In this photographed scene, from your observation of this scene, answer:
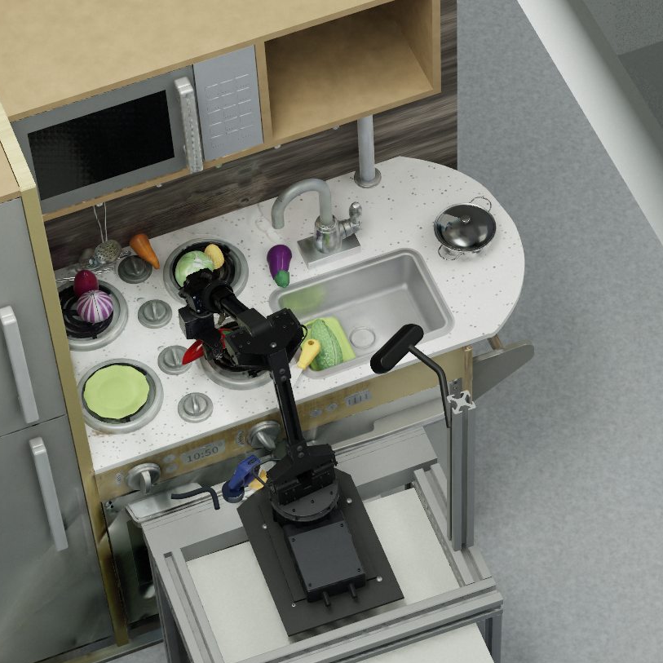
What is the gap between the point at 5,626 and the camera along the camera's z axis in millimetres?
4293

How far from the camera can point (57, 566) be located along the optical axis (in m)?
4.214

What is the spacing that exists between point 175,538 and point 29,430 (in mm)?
266

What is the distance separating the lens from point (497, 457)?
15.316 feet

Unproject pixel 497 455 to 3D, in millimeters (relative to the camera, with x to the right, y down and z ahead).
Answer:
(289, 216, 4670)

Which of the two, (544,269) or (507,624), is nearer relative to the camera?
(507,624)

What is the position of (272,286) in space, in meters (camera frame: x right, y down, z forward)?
(-0.093, -0.071, 4.225)

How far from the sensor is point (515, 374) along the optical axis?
4.769 metres

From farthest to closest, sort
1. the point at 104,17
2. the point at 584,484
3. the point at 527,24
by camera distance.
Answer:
the point at 527,24 > the point at 584,484 > the point at 104,17

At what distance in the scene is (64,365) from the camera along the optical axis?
3808 mm

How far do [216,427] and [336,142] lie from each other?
529mm

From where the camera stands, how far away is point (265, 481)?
3.971 m

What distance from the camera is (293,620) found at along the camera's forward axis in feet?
12.568

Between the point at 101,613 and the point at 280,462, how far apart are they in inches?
27.03

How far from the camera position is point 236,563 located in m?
3.944

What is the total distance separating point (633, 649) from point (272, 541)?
82.1 cm

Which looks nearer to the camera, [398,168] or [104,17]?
[104,17]
